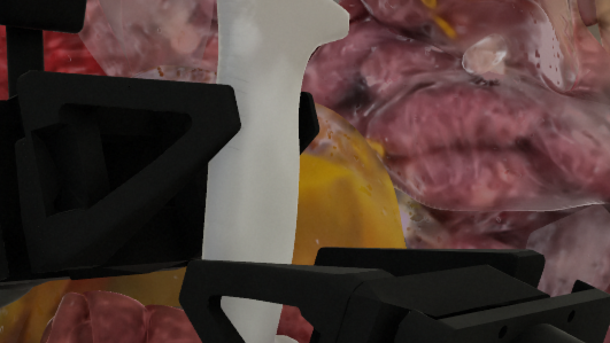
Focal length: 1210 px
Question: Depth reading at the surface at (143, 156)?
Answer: about 47.6 cm

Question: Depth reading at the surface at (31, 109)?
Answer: about 40.2 cm

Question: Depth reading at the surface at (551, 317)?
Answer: about 34.4 cm

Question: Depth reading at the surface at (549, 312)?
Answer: about 34.1 cm

